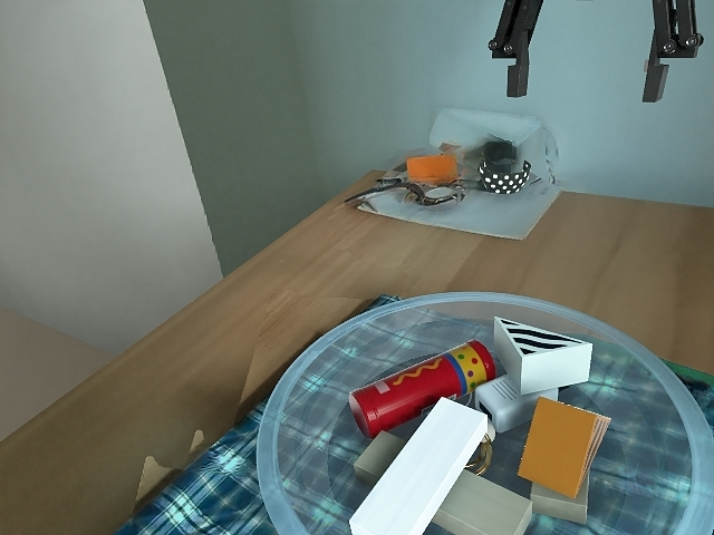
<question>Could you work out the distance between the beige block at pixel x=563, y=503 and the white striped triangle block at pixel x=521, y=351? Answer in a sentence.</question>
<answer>The distance from the beige block at pixel x=563, y=503 to the white striped triangle block at pixel x=521, y=351 is 3.1 inches.</answer>
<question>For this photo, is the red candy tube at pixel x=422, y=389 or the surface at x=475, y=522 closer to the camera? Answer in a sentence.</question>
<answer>Looking at the red candy tube at pixel x=422, y=389 and the surface at x=475, y=522, the camera sits closer to the surface at x=475, y=522.</answer>
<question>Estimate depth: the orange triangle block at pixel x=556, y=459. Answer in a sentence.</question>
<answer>The distance from the camera to the orange triangle block at pixel x=556, y=459 is 10.7 inches.</answer>
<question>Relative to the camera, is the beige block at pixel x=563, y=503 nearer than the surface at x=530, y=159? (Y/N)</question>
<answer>Y</answer>
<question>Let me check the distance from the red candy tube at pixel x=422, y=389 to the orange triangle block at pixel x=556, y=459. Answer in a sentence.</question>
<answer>The distance from the red candy tube at pixel x=422, y=389 to the orange triangle block at pixel x=556, y=459 is 3.2 inches.</answer>
